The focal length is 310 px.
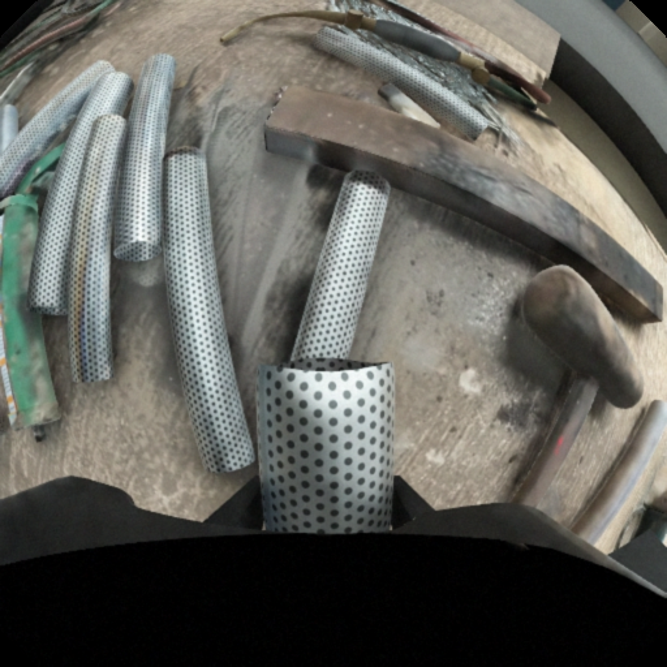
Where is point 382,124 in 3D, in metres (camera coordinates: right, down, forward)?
(0.043, -0.186, 0.227)

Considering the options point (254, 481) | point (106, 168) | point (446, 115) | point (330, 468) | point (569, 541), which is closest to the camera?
point (569, 541)

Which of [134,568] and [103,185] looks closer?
[134,568]

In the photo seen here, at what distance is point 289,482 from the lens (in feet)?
0.285

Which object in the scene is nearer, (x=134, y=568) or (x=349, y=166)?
(x=134, y=568)

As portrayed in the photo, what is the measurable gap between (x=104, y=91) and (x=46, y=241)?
0.180m

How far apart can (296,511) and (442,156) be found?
281 mm

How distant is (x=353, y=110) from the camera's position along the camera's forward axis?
0.225 meters

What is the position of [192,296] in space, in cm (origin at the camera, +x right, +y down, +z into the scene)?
(-9.8, -2.6, 19.6)

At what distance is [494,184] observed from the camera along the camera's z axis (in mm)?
236

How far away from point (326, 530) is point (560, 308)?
24.1 cm

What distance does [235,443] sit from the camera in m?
0.196

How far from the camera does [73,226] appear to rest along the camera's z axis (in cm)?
17.6

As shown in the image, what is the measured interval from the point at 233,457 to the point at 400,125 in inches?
11.99

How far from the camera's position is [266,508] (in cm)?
9.6

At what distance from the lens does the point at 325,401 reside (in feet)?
0.281

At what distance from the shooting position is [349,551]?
0.048 ft

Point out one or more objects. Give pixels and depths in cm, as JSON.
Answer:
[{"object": "wooden mallet", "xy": [575, 313], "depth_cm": 20.0}, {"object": "welding torch", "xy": [349, 20], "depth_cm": 23.4}, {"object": "long rectangular bar", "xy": [515, 193], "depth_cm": 23.9}, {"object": "silver perforated metal tube", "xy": [301, 437], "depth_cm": 8.6}]
